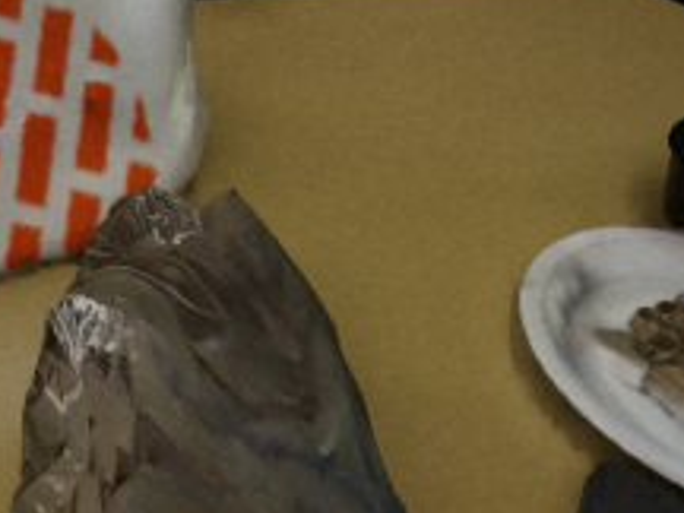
Give the 3D distance separating the spot at [625, 49] and the spot at [524, 387]. A rough figure will do.

58 cm.

dist the spot at [498, 58] to the spot at [153, 137]? A rough figure will do.

47 cm.

Estimate depth: the spot at [489, 400]. A rough figure will do.

36 cm.

what is distance of the spot at [574, 308] to the camera
A rough figure will do.

44 cm.

Along the optical axis, what's the offset from the spot at [153, 137] to the spot at [625, 49]? A rough figure will do.

40 cm.

Say whether the spot at [498, 58] is located less than 100 cm from the camera that shot this. Reply YES or NO.

YES.

depth check: the spot at [524, 387] beyond the spot at [606, 311]? Reply YES or NO.

NO.

